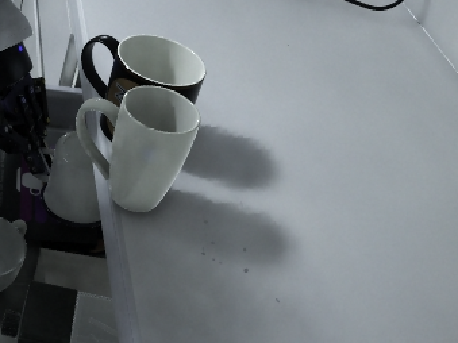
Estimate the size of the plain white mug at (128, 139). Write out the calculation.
Physical span ≈ 10.3 cm
Endpoints: (77, 113), (182, 166)
Span in pixels = √((182 - 77)² + (166 - 113)²) = 118 px
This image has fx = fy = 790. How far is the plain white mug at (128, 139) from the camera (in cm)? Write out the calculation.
Distance = focal length · physical span / span in pixels = 790 · 10.3 / 118 = 69.0 cm
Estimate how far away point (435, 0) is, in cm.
126.8
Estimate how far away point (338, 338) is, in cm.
67.9
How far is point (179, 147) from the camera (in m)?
0.675
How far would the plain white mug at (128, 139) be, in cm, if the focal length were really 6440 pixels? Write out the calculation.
Distance = focal length · physical span / span in pixels = 6440 · 10.3 / 118 = 562.1 cm
